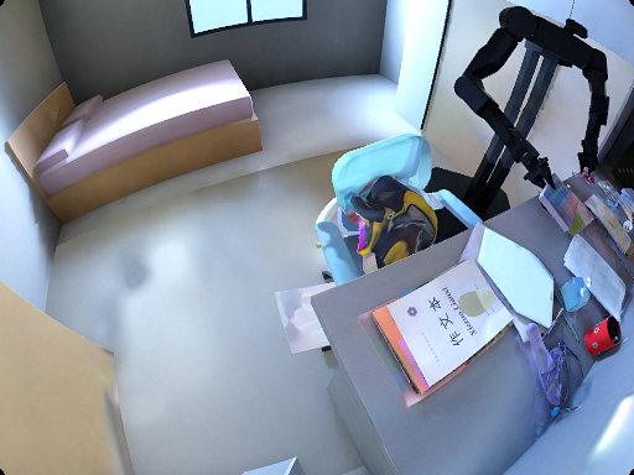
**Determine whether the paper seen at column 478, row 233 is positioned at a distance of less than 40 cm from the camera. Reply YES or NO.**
NO

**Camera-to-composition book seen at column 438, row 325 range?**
about 49.2 cm

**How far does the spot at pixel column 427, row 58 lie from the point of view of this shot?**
about 185.5 cm

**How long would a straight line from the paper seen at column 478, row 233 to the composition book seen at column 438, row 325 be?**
about 32.5 cm

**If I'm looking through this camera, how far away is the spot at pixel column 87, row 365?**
about 83.8 cm

